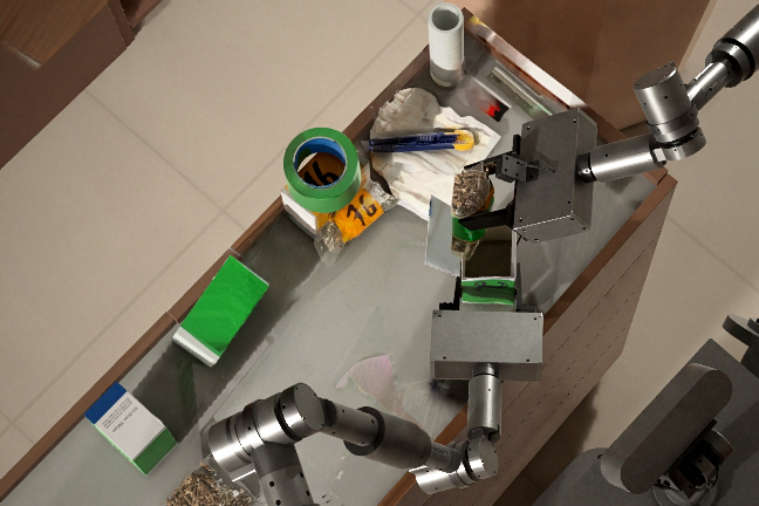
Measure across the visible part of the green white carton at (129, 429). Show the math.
Real size ≈ 6.4 cm
Edge pixels: (114, 446), (148, 410)
Size in the image = √((148 − 114)² + (446 − 410)²) = 50 px
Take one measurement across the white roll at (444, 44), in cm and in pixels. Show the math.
Real size ≈ 4.9 cm
Edge pixels: (428, 44), (463, 44)
Size in the image = 463 − 428 = 35 px
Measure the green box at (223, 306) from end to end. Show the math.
Real size ≈ 14.2 cm
Edge pixels: (191, 353), (250, 269)
Size in the image = √((250 − 191)² + (353 − 269)²) = 103 px
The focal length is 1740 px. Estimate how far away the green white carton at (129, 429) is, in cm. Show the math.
Depth = focal length × real size ÷ size in the image = 1740 × 6.4 ÷ 50 = 222.7 cm
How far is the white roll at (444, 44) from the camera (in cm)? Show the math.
Depth = focal length × real size ÷ size in the image = 1740 × 4.9 ÷ 35 = 243.6 cm
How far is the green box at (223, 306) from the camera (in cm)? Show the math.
Depth = focal length × real size ÷ size in the image = 1740 × 14.2 ÷ 103 = 239.9 cm
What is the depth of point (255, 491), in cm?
237.9
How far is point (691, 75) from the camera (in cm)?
365.9
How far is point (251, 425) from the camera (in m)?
1.925
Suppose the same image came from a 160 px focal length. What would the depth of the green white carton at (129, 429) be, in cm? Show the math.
Depth = focal length × real size ÷ size in the image = 160 × 6.4 ÷ 50 = 20.5 cm
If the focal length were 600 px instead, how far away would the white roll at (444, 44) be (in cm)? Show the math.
Depth = focal length × real size ÷ size in the image = 600 × 4.9 ÷ 35 = 84.0 cm
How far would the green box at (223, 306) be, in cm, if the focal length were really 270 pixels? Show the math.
Depth = focal length × real size ÷ size in the image = 270 × 14.2 ÷ 103 = 37.2 cm
